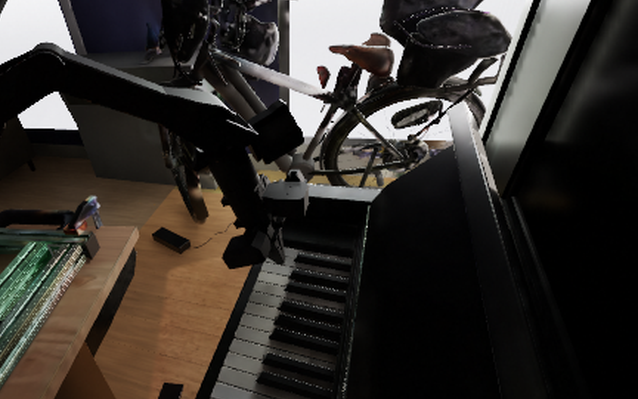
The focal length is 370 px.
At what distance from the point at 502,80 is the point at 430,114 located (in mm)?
1309

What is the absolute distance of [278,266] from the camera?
2.034 feet

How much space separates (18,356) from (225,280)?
119.4cm

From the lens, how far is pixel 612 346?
0.301 metres

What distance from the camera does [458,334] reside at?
1.132ft

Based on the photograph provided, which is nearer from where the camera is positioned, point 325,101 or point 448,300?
point 448,300

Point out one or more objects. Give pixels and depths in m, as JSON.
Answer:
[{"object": "bicycle", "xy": [440, 36], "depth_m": 1.492}]

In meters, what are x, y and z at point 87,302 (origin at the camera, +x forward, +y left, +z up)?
(0.522, 0.388, -0.169)

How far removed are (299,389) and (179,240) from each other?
1.492 meters

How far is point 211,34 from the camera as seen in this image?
4.618ft

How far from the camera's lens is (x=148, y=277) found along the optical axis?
5.161 ft

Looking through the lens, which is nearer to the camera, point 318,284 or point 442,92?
point 318,284

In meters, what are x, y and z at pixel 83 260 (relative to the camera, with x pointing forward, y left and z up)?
(0.594, 0.444, -0.111)

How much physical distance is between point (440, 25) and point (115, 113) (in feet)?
5.435

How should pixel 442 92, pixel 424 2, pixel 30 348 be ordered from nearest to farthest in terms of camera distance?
1. pixel 30 348
2. pixel 424 2
3. pixel 442 92

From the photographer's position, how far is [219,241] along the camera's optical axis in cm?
182.6

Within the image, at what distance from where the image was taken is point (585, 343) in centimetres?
32.8

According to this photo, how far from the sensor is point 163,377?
115.6 centimetres
